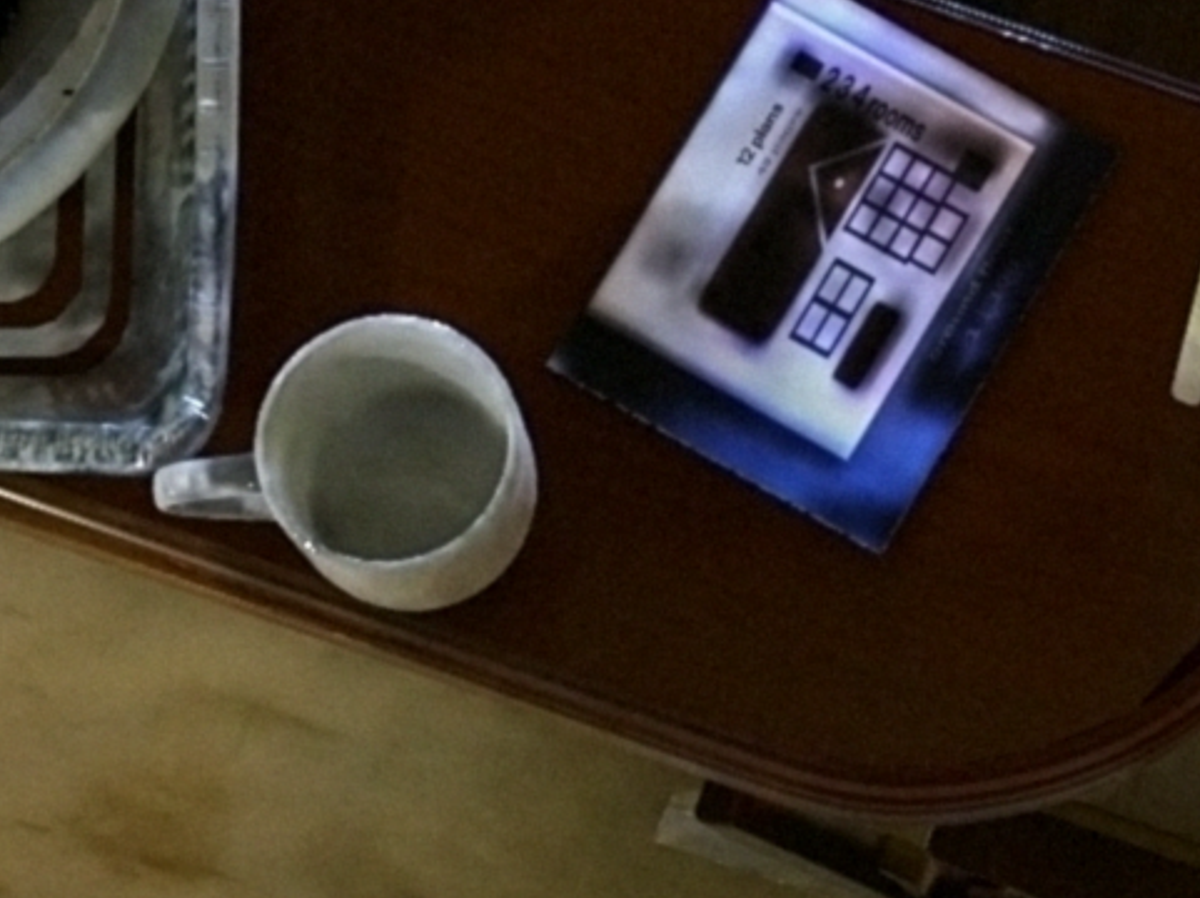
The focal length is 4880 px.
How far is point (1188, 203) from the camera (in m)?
1.659
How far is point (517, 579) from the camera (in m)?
1.625
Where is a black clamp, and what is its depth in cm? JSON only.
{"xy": [849, 849], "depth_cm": 167.4}
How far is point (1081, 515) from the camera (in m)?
1.634
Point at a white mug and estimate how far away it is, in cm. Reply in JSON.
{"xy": [425, 470], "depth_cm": 162.5}
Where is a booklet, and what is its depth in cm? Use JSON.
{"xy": [754, 258], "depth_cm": 164.7}
